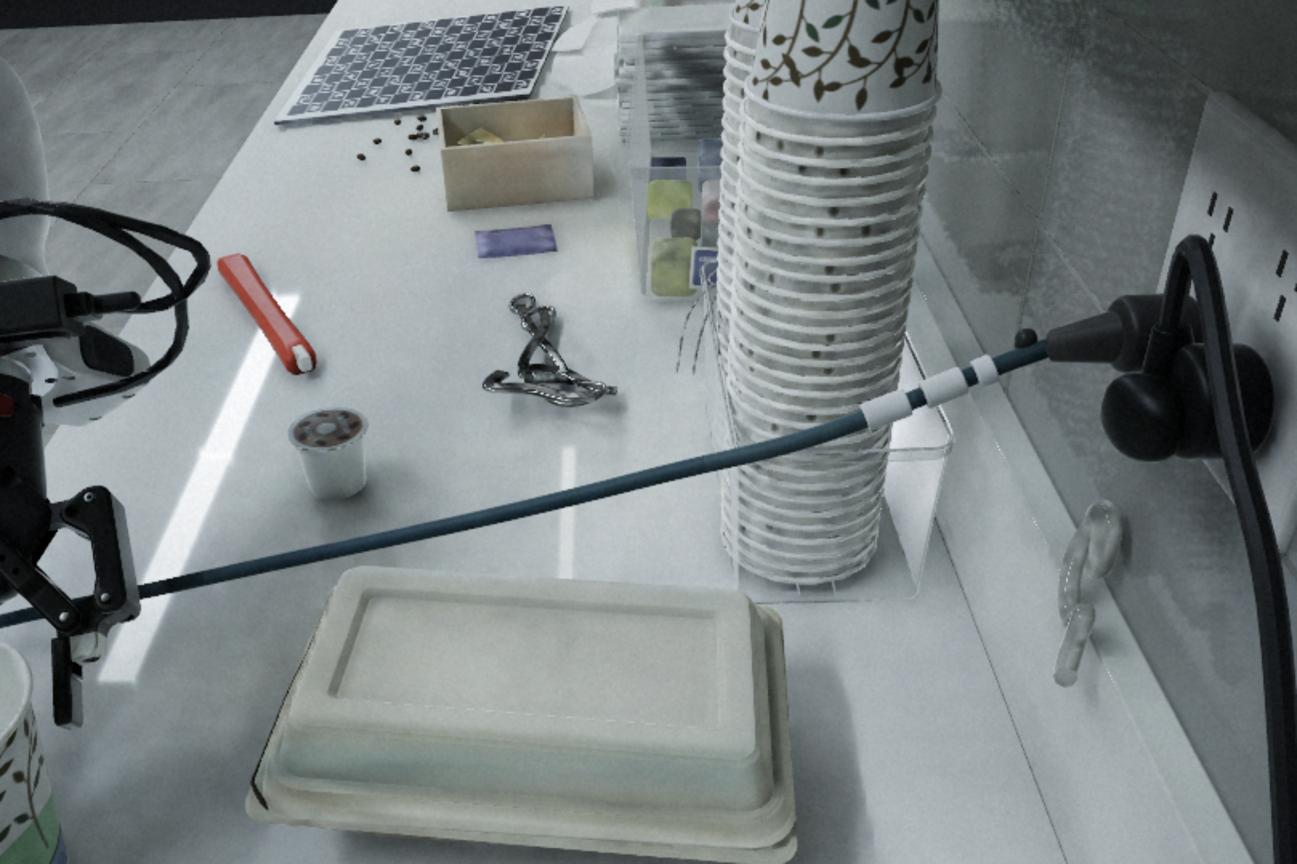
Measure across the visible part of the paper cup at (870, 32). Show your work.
Actual size ≈ 7.7 cm
Opposite edges: (758, 32), (937, 32)
Size in the image = 937 - 758 = 179 px
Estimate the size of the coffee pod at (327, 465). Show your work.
Actual size ≈ 6.1 cm
Opposite edges: (327, 407), (327, 500)
Size in the image = 500 - 407 = 93 px
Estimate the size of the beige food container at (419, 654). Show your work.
Actual size ≈ 22.2 cm
Opposite edges: (287, 692), (790, 730)
Size in the image = √((790 - 287)² + (730 - 692)²) = 504 px
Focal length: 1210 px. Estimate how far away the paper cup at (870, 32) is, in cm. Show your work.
Distance = focal length × actual size / size in the image = 1210 × 7.7 / 179 = 52.1 cm
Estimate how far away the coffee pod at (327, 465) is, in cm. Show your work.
Distance = focal length × actual size / size in the image = 1210 × 6.1 / 93 = 79.4 cm
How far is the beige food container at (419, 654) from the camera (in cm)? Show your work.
Distance = focal length × actual size / size in the image = 1210 × 22.2 / 504 = 53.3 cm
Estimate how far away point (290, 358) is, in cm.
91.1
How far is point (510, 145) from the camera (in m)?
1.12
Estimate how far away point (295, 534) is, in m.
0.76
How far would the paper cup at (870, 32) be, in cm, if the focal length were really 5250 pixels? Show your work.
Distance = focal length × actual size / size in the image = 5250 × 7.7 / 179 = 225.8 cm
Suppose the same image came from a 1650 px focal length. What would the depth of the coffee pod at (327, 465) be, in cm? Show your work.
Distance = focal length × actual size / size in the image = 1650 × 6.1 / 93 = 108.2 cm
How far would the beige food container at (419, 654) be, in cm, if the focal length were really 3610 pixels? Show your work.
Distance = focal length × actual size / size in the image = 3610 × 22.2 / 504 = 159.0 cm
